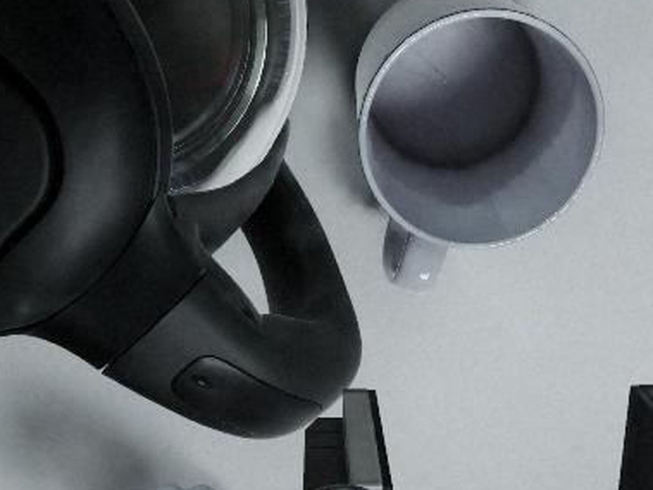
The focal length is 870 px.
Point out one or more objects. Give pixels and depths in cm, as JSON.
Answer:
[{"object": "mug", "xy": [452, 111], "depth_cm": 40.5}]

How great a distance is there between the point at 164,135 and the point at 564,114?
0.671 feet

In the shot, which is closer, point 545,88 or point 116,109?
point 116,109

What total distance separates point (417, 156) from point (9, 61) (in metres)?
0.25

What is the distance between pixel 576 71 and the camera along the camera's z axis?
317 millimetres

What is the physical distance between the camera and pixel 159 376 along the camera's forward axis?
0.21 meters

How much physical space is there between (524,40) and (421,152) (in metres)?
0.07

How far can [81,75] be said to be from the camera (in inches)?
7.38

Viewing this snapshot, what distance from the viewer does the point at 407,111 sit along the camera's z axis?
1.330ft

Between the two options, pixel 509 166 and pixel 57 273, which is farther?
pixel 509 166

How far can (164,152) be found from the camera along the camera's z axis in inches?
7.96

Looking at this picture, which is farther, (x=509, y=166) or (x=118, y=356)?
(x=509, y=166)

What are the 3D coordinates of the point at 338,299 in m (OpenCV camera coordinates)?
(0.004, 0.018, 0.292)

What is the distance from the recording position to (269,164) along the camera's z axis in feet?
1.04

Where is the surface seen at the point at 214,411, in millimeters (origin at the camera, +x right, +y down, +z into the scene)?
(-29, 43, 224)

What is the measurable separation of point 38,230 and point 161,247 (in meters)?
0.03

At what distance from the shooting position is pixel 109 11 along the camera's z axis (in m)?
0.19

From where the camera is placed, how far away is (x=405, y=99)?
403 millimetres
